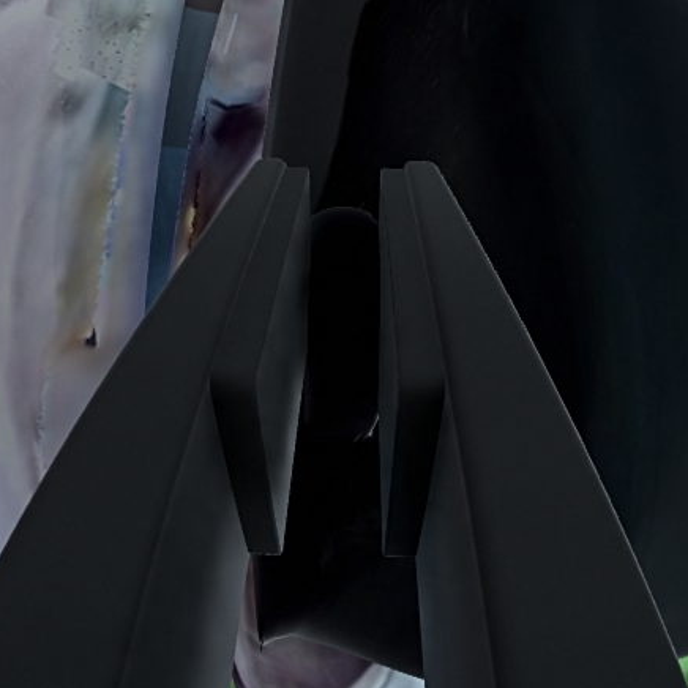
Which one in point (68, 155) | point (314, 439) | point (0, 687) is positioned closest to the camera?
point (0, 687)

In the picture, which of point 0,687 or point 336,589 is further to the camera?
point 336,589

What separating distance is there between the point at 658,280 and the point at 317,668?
103 millimetres

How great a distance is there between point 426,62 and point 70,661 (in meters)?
0.11

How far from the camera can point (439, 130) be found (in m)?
0.09

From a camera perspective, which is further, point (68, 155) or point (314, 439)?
point (68, 155)

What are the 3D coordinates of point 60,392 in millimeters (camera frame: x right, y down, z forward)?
(-77, 15, 135)

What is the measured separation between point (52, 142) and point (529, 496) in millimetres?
164

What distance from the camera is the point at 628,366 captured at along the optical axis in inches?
3.39

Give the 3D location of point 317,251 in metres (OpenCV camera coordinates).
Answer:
(-0.003, -0.012, 0.072)

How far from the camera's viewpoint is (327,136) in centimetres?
9.3

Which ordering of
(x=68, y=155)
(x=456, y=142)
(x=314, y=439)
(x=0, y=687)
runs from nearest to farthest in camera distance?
(x=0, y=687) → (x=314, y=439) → (x=456, y=142) → (x=68, y=155)

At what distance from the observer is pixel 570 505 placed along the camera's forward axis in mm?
25

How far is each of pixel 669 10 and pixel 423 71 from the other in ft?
0.25

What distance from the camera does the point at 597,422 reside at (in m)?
0.08

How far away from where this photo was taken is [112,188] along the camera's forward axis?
0.14 metres

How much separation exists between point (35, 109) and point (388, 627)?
166 mm

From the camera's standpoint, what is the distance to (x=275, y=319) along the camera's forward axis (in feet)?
0.14

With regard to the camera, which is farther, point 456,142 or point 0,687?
point 456,142

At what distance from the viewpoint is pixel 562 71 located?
0.319 ft

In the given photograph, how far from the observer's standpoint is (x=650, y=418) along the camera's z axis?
8.6 centimetres

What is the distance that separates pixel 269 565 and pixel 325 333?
1.46 inches

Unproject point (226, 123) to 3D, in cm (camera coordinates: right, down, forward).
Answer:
(-3.7, -6.7, 15.6)
